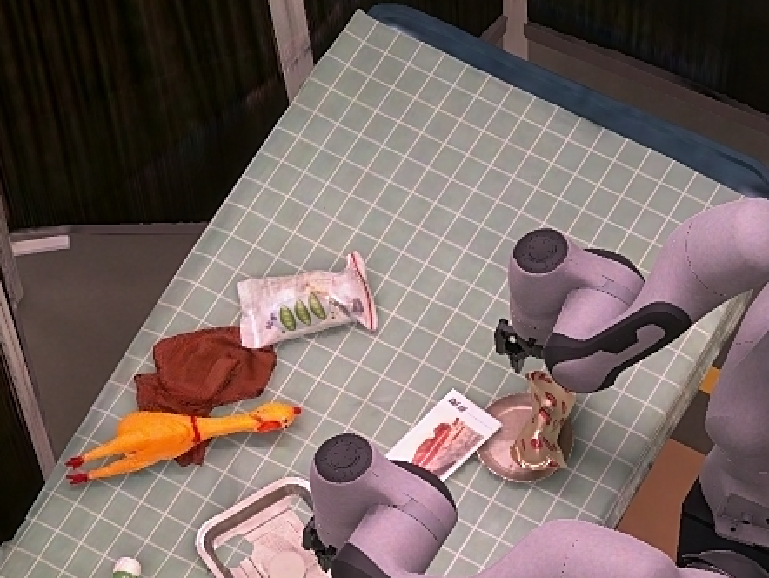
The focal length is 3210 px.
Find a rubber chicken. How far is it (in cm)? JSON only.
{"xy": [173, 436], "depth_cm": 439.6}
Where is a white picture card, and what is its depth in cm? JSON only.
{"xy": [439, 453], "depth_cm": 444.0}
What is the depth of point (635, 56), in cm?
535.0
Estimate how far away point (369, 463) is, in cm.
373.3
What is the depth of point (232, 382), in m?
4.50
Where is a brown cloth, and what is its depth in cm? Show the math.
Pixel: (221, 380)
Edges: (134, 379), (274, 366)
Size in pixels = sqrt((274 - 134)^2 + (379 - 366)^2) = 141 px
Real size: about 19.7 cm
Distance from the camera = focal length * real size / size in pixels = 3210 * 19.7 / 141 = 448.5 cm
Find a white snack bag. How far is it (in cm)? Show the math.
Pixel: (274, 296)
Edges: (242, 310), (370, 289)
Size in pixels = sqrt((370 - 242)^2 + (310 - 289)^2) = 130 px
Real size: about 18.4 cm
Distance from the camera = focal length * real size / size in pixels = 3210 * 18.4 / 130 = 454.3 cm
